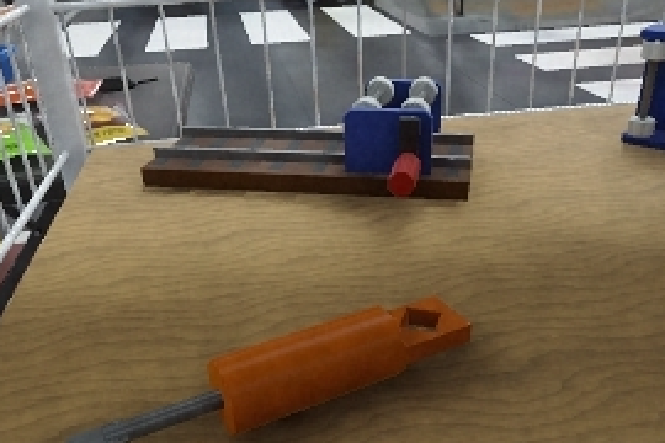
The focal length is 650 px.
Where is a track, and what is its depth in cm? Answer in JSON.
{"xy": [373, 151], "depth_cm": 28.3}
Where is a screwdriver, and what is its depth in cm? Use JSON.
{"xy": [358, 338], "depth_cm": 16.6}
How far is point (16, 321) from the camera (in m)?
0.21
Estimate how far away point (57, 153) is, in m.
0.37
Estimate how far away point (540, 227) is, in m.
0.26
